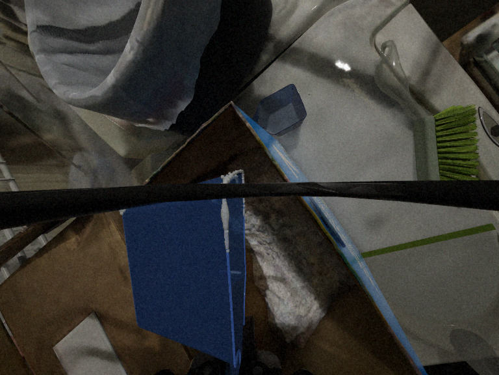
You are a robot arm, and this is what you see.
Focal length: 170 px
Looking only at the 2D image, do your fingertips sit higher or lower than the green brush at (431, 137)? lower
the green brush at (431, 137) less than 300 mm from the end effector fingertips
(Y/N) N
